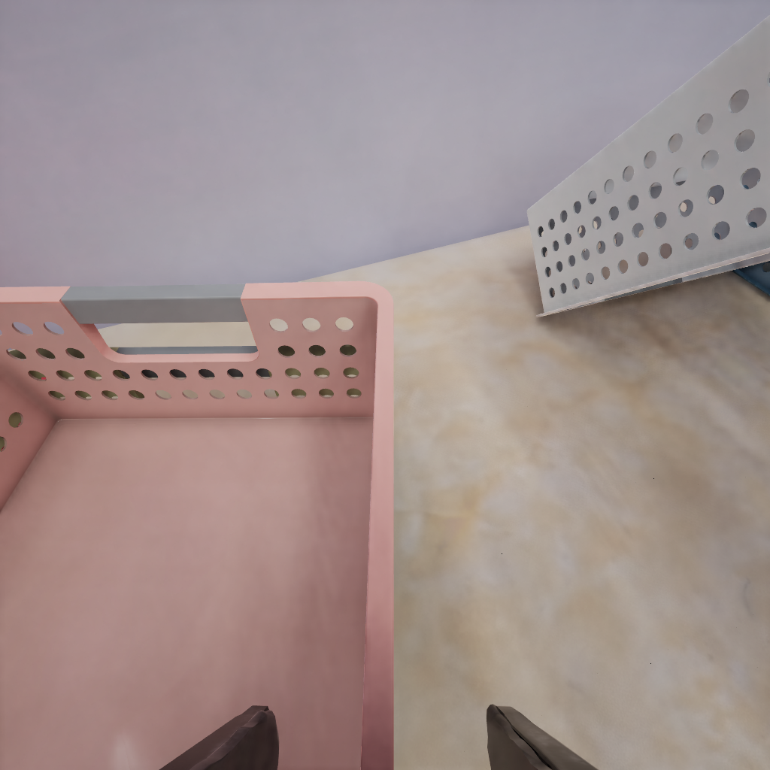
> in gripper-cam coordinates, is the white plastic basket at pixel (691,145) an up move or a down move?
up
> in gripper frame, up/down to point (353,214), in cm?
up by 13.4 cm
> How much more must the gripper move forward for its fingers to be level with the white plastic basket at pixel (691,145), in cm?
14.7 cm
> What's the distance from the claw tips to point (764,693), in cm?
21.3 cm
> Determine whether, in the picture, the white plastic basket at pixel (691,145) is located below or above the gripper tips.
above
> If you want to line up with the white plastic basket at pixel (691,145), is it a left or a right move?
right
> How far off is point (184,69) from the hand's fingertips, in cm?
34.3 cm
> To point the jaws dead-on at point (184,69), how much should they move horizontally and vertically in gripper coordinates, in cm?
left by 12.7 cm / up by 20.8 cm
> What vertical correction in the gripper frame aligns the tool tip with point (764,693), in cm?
down by 10.0 cm
